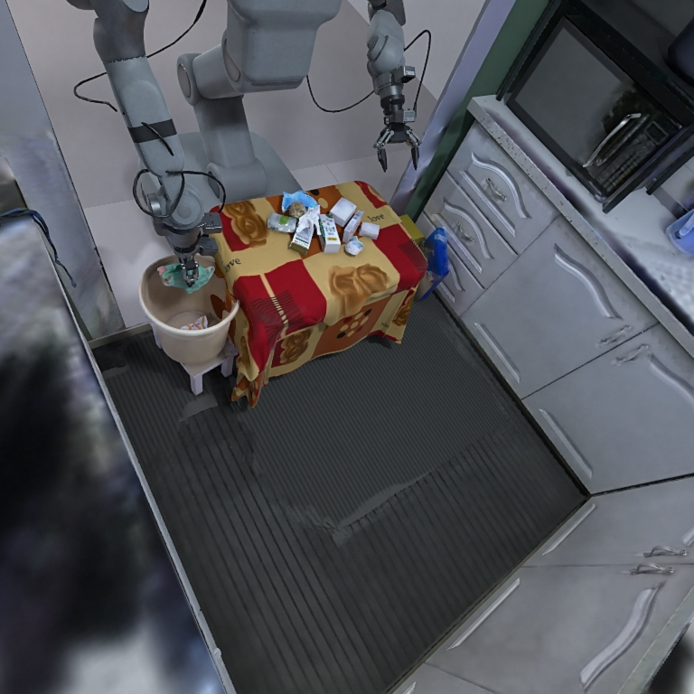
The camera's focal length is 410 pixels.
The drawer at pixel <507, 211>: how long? ~47 cm.
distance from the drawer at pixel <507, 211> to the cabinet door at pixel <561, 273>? ~30 cm.
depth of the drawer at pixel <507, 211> ~151 cm.
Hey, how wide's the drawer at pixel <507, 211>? ~21 cm.
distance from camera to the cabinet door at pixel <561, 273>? ~142 cm.
